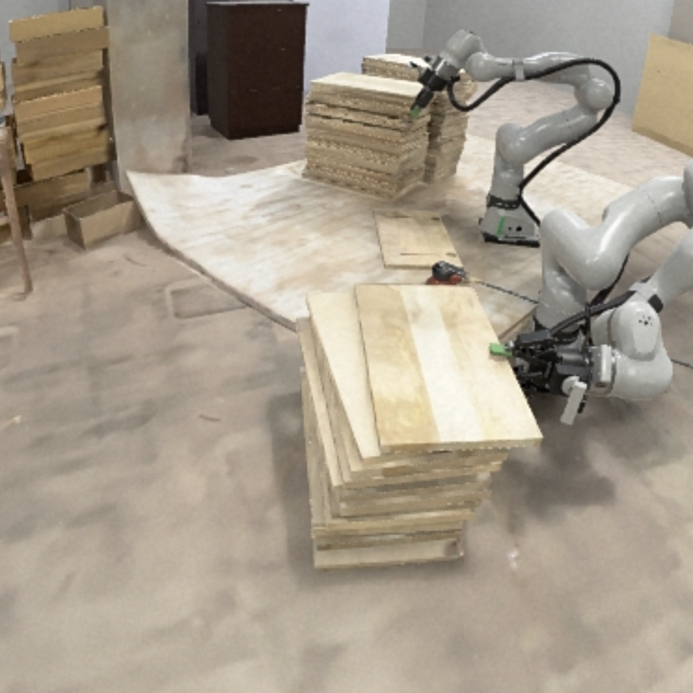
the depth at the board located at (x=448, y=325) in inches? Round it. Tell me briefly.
41 inches from the camera.
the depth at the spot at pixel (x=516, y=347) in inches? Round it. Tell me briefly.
37 inches from the camera.
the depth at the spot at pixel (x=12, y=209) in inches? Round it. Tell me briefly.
55 inches from the camera.
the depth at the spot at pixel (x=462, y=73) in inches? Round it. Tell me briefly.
83 inches from the camera.
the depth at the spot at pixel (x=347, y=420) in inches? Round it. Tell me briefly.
34 inches from the camera.
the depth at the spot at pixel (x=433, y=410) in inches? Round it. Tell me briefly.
33 inches from the camera.
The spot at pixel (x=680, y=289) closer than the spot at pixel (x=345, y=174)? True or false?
true
